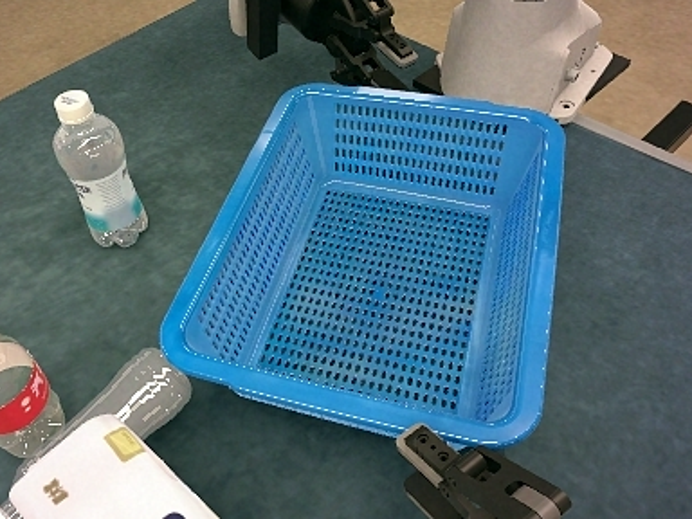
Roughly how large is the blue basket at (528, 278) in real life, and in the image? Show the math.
Real span ≈ 26.6 cm
Edge pixels: (210, 228), (553, 290)
Span in pixels = √((553 - 210)² + (290 - 228)²) = 349 px
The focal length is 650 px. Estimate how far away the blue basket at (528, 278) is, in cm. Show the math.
Distance = focal length × real span / span in pixels = 650 × 26.6 / 349 = 49.5 cm
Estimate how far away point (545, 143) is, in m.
0.574
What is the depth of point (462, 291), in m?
0.596
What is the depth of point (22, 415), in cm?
47.7
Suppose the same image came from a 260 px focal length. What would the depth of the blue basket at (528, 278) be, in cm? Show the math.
Distance = focal length × real span / span in pixels = 260 × 26.6 / 349 = 19.8 cm
